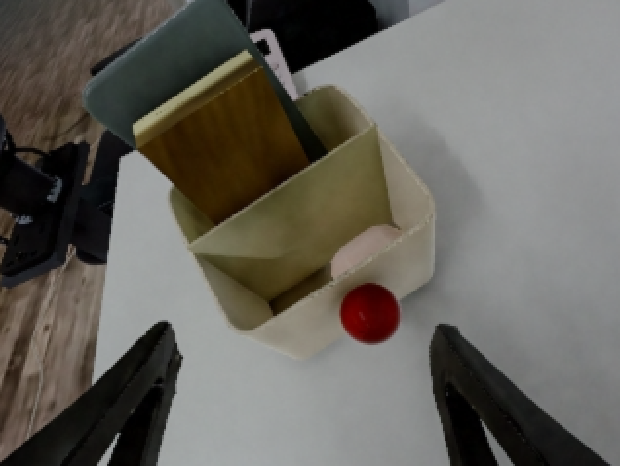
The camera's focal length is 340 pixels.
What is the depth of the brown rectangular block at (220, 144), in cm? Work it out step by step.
Actual size ≈ 6.2 cm
Endpoints: (169, 179), (280, 105)
Size in pixels = √((280 - 169)² + (179 - 105)²) = 133 px
Distance = focal length · actual size / size in pixels = 340 · 6.2 / 133 = 15.8 cm
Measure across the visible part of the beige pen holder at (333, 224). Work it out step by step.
Actual size ≈ 12.5 cm
Endpoints: (216, 305), (414, 169)
Size in pixels = √((414 - 216)² + (305 - 169)²) = 240 px
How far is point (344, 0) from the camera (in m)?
0.94
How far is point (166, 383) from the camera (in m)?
0.09
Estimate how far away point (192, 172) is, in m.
0.16
